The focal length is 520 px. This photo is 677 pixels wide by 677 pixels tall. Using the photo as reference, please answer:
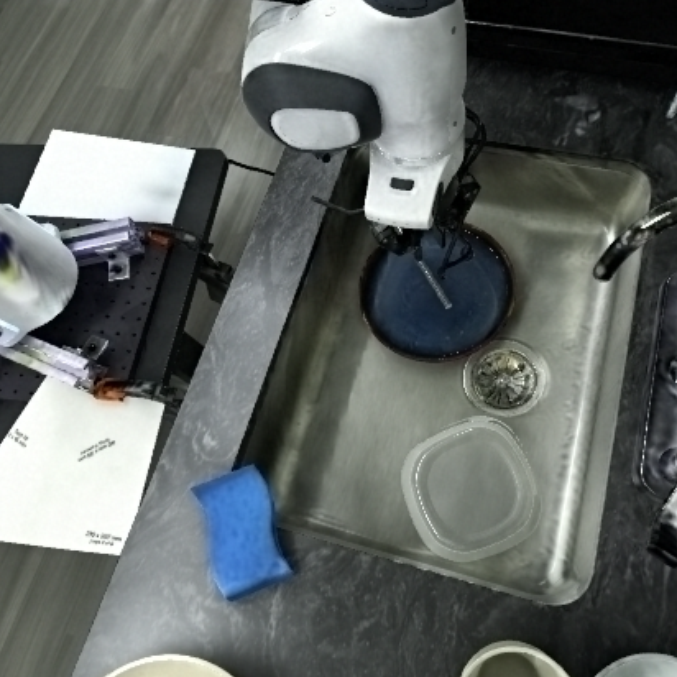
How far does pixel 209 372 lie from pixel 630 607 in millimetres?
507

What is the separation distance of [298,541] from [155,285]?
47.5cm

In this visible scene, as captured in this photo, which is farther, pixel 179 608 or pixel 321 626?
pixel 179 608

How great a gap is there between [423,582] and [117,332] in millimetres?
572

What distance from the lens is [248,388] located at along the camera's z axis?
0.615m

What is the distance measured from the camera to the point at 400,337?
731 millimetres

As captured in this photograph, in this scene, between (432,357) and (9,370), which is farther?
(9,370)

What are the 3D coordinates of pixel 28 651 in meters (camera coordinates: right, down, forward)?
(-0.785, 0.808, 1.407)

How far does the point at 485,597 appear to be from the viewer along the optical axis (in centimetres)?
47.4

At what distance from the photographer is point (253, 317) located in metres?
0.650

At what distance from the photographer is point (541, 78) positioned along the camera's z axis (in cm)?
69.8

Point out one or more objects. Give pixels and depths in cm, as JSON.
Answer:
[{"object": "blue sponge", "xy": [250, 506], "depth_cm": 54.1}, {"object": "white paper", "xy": [25, 488], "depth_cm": 74.6}]

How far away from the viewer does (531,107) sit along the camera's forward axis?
2.239 feet

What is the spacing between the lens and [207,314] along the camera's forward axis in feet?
5.524

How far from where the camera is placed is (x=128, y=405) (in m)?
0.765

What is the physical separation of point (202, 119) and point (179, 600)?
182.2 centimetres

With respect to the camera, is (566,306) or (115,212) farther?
(115,212)

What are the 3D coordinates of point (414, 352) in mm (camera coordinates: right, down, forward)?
(108, 21, 716)
